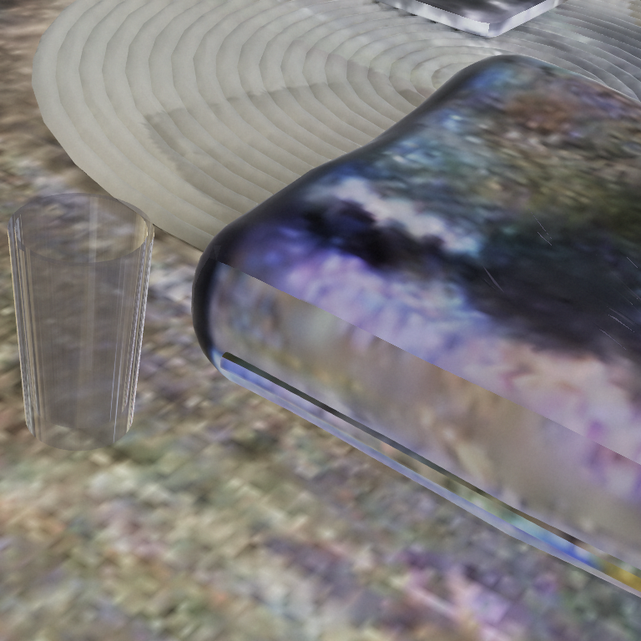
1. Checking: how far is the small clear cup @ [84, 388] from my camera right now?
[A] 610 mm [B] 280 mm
B
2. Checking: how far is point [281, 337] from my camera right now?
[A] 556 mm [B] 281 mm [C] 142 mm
B
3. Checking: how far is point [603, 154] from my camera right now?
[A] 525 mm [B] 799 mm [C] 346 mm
C
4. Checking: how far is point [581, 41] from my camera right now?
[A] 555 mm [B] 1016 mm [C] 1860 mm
A
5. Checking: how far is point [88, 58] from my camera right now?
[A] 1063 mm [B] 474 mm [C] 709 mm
B
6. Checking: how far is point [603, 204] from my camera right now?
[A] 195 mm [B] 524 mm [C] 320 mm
C
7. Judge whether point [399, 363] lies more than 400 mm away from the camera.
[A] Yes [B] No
B
